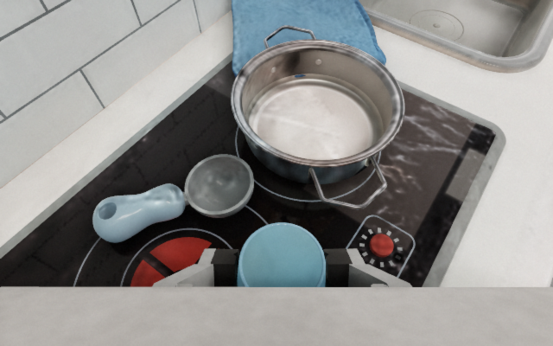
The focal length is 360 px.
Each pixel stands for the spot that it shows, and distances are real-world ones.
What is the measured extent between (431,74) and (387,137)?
10.7 centimetres

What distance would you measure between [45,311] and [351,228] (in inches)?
5.64

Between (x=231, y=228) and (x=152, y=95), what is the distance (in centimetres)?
12.1

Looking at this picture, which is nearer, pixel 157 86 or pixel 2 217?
pixel 2 217

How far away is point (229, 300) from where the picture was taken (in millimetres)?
99

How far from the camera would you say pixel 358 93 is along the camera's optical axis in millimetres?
246

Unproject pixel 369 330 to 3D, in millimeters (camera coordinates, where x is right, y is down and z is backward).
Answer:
(22, 38, -87)

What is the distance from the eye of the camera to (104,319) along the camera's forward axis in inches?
3.58

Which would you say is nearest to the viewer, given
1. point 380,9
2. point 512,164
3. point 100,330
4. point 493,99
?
point 100,330

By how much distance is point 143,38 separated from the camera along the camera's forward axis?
0.247 m

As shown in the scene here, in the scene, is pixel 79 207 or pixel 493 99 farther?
pixel 493 99

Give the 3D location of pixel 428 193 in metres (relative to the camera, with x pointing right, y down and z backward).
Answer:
(0.087, 0.012, -0.208)

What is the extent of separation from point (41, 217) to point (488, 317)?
0.696ft

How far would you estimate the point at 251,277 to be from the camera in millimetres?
130

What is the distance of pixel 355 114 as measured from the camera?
0.239m

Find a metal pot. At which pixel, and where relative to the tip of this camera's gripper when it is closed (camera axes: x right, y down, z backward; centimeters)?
[341, 103], offset (4.2, -8.6, -8.5)

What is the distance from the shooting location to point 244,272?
0.131m

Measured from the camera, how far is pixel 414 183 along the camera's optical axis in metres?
0.212
